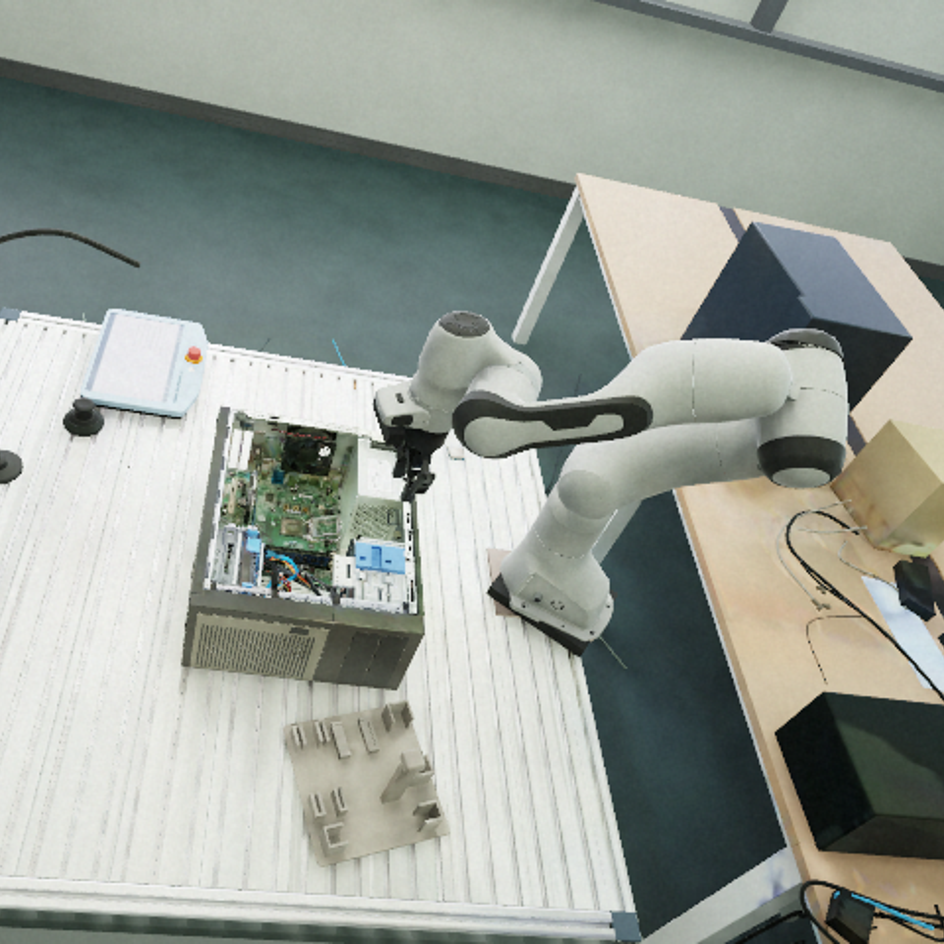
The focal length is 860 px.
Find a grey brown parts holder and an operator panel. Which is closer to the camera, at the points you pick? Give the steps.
Grey brown parts holder: at (360, 793), depth ~ 128.5 cm
Operator panel: at (158, 376), depth ~ 177.4 cm
Comparison: 128.5 < 177.4
Closer to the camera: grey brown parts holder
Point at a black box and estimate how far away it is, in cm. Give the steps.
Pixel: (870, 791)
Edges: (912, 857), (924, 702)
Size in the image = sqrt((924 - 912)**2 + (857 - 702)**2) = 155 px
Real size ~ 26.4 cm
Distance from the camera = focal length * real size / size in the image = 860 * 26.4 / 155 = 146.5 cm
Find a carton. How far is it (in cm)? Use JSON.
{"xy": [895, 469], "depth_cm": 200.8}
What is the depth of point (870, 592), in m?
1.946
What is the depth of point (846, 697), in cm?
150.4
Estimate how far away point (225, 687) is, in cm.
136.1
